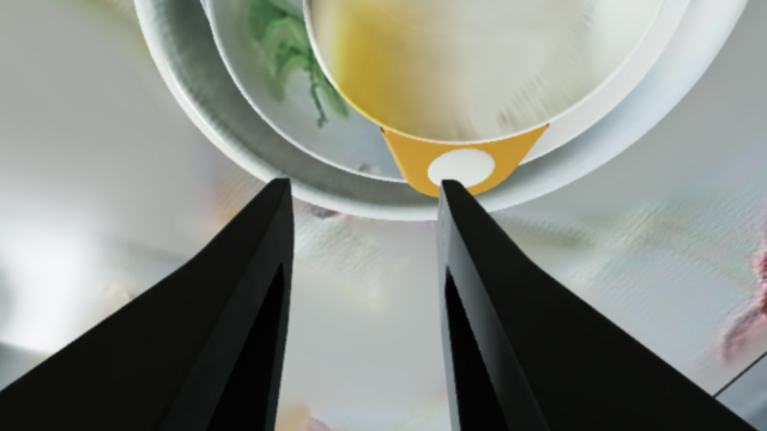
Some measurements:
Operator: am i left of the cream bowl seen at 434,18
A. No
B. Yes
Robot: B. Yes
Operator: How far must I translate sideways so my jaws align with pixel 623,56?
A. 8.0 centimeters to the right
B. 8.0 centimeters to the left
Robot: A. 8.0 centimeters to the right
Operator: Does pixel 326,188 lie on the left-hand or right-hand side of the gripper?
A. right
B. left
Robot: B. left
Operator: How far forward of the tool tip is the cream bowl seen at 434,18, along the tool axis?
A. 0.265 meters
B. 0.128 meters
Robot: B. 0.128 meters
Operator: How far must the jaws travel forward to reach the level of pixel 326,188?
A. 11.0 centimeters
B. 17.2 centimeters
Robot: A. 11.0 centimeters
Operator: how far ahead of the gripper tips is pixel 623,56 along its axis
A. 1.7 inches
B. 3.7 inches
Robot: B. 3.7 inches
